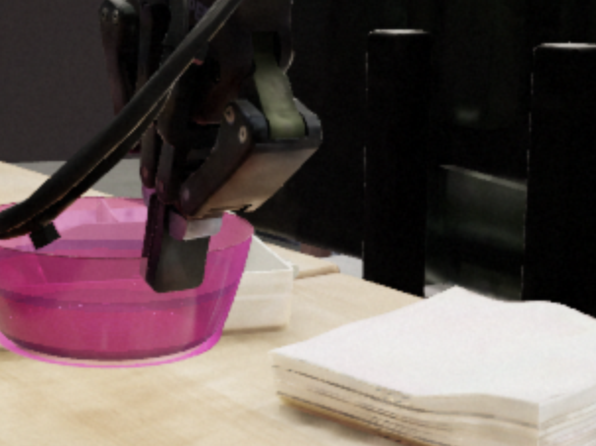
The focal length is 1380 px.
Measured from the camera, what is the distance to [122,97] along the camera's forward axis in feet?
1.70

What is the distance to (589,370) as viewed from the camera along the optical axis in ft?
2.24

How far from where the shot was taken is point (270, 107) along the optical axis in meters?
0.45

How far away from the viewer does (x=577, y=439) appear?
656mm

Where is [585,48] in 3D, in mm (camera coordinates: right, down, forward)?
(281, -171, 1383)

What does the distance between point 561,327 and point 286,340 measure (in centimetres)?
18.3

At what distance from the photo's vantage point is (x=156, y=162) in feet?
1.64

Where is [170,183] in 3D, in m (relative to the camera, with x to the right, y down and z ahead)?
(-0.045, -0.014, 0.489)

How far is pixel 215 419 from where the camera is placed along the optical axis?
72.7cm

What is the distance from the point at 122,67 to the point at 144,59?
32 millimetres

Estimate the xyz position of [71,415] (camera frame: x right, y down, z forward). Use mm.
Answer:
(-121, 103, 730)

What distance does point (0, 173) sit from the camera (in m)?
1.48

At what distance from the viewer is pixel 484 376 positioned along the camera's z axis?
0.68m

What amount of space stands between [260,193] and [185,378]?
13.42 inches

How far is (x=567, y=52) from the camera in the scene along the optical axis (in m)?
1.38
